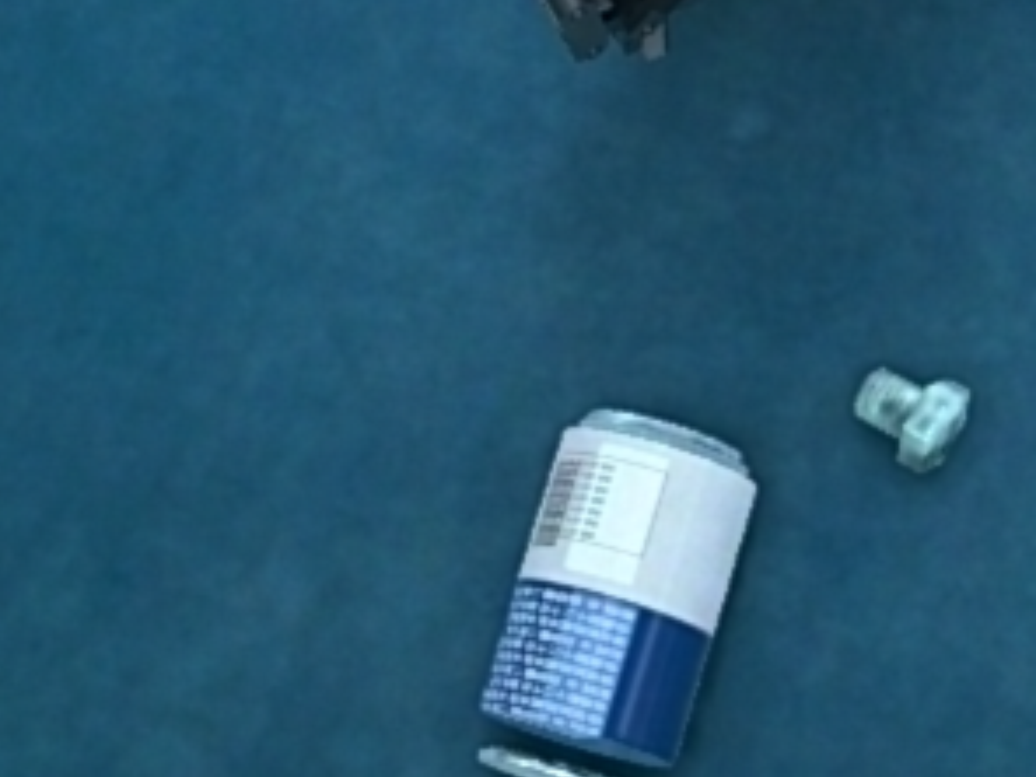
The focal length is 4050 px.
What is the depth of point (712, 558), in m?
1.26
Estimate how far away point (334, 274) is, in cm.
132.9
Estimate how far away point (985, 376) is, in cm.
132.9
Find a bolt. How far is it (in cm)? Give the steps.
Position in the image: (897, 404)
Endpoints: (861, 389), (955, 436)
Apparent size = sqrt((955 - 861)^2 + (436 - 389)^2) = 105 px
Physical size ≈ 3.4 cm
Distance from the camera = focal length * physical size / apparent size = 4050 * 3.4 / 105 = 131.1 cm
